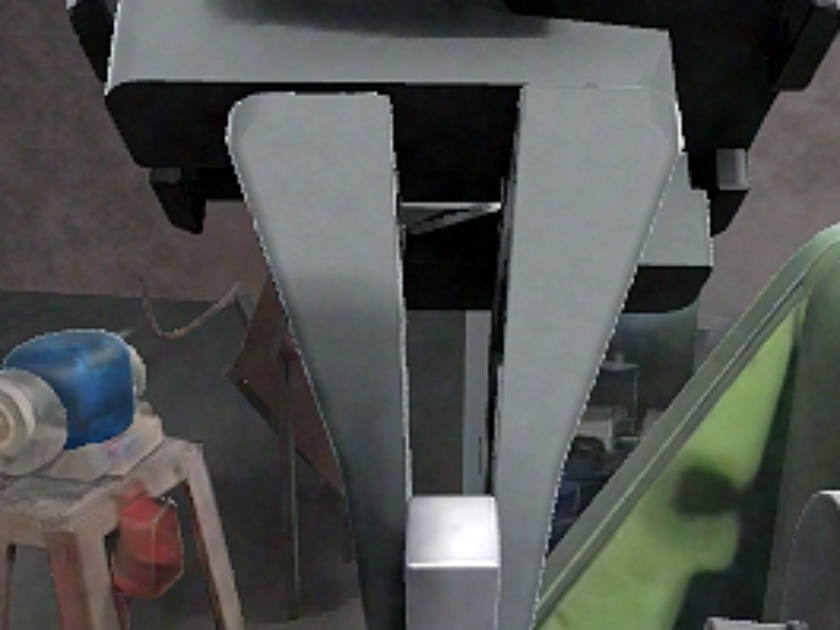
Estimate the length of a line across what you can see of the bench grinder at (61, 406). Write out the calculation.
Real span ≈ 19.2 cm
Endpoints: (61, 332), (61, 477)
Apparent span = 477 − 332 = 145 px
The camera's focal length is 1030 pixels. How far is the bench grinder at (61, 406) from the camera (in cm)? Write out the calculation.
Distance from the camera = focal length × real span ÷ apparent span = 1030 × 19.2 ÷ 145 = 136.4 cm
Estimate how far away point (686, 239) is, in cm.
17.0
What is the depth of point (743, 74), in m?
0.156
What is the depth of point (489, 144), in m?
0.136
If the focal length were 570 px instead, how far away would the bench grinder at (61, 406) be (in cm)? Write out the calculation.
Distance from the camera = focal length × real span ÷ apparent span = 570 × 19.2 ÷ 145 = 75.5 cm
